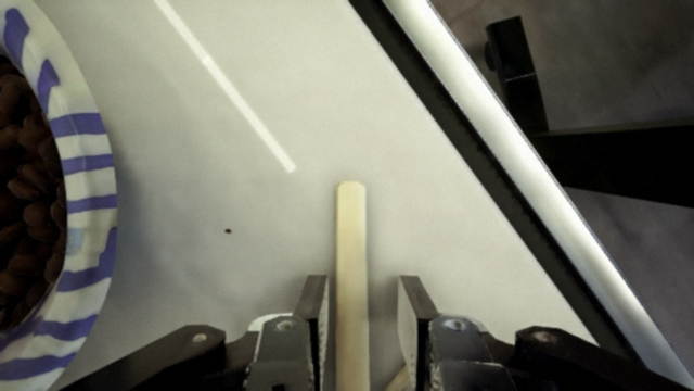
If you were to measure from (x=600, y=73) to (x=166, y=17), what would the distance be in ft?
3.675

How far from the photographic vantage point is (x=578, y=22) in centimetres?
94.6

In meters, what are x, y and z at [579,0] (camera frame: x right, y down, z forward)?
(0.579, -0.485, 0.940)

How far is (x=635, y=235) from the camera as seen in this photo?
1013 millimetres

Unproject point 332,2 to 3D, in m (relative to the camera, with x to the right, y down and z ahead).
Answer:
(-0.005, -0.065, 0.128)

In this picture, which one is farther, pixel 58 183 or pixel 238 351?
pixel 58 183

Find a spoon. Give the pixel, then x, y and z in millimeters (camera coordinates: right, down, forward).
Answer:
(350, 331), at (1, 48, 134)

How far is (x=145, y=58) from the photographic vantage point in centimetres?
13.0

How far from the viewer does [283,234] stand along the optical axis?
0.138 meters

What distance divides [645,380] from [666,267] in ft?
4.148

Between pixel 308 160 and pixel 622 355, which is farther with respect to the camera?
pixel 622 355

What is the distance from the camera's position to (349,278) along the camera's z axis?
0.133 metres

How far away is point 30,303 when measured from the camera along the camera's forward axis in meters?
0.117

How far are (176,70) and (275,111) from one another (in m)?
0.037

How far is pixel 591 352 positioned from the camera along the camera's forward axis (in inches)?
3.08

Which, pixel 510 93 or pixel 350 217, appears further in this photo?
pixel 510 93

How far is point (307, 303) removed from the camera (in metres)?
0.109

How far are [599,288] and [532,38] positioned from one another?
940 millimetres
